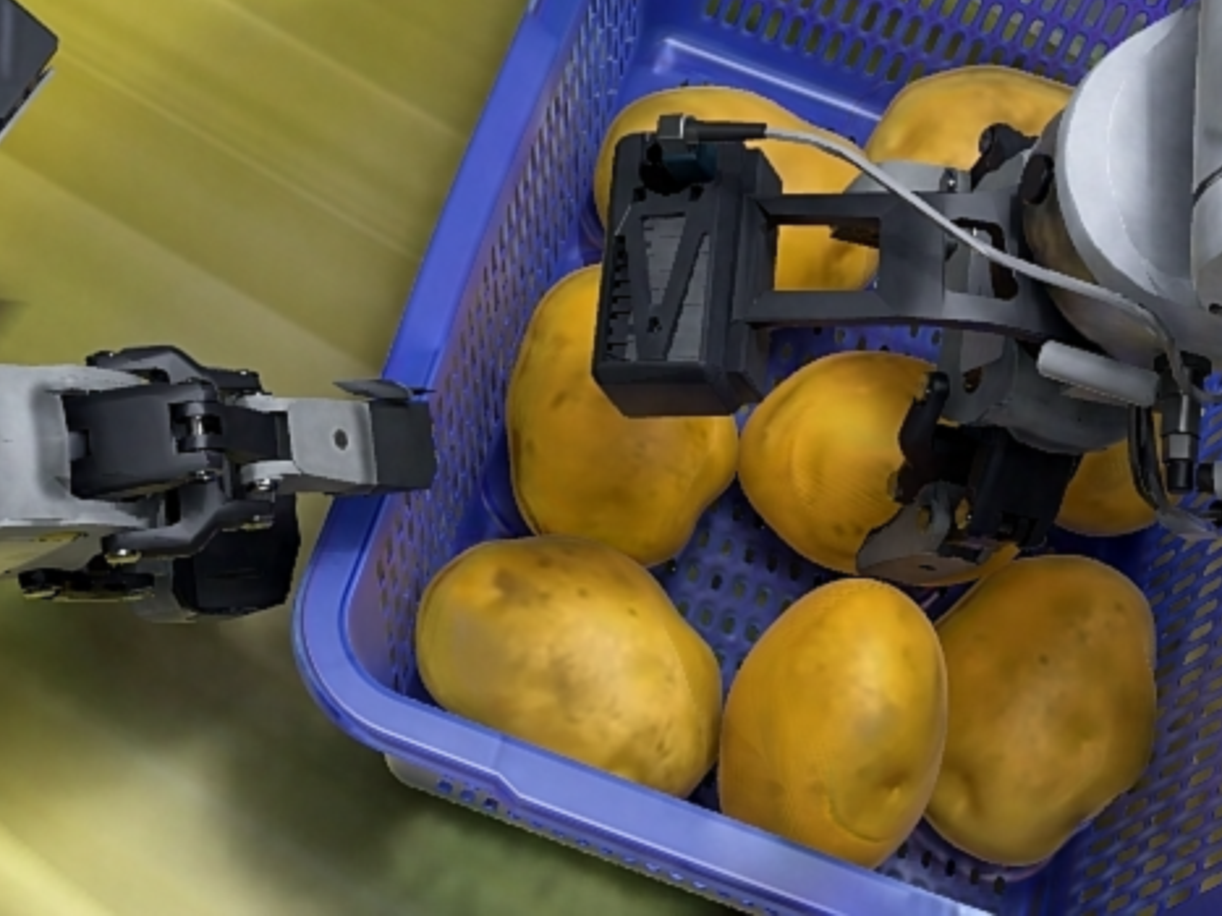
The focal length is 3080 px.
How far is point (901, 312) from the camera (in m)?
0.725
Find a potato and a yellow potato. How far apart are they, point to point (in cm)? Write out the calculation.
Potato: pixel (1068, 647), depth ≈ 84.2 cm
Yellow potato: pixel (877, 713), depth ≈ 78.7 cm
Difference in the image plane ≈ 5.8 cm
Depth difference = 84.2 - 78.7 = 5.5 cm
Straight-line distance = √(difference in the image plane² + depth difference²) = √(5.8² + 5.5²) = 8.0 cm
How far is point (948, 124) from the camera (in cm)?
94.3
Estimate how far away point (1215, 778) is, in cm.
81.9
